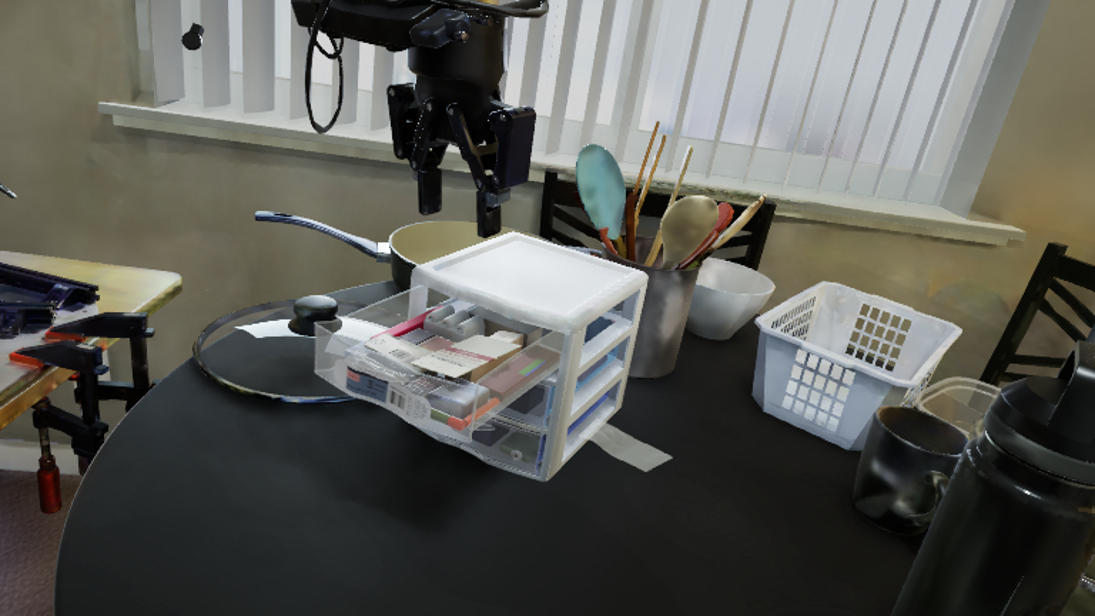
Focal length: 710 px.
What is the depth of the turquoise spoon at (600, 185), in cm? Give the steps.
Real span ≈ 12.1 cm
Endpoints: (587, 144), (618, 236)
Span in pixels = sqrt((618 - 587)^2 + (236 - 144)^2) = 97 px
Depth = focal length * real span / span in pixels = 710 * 12.1 / 97 = 88.6 cm
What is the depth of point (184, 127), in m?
1.352
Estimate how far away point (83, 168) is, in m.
1.413
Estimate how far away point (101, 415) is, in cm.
164.5
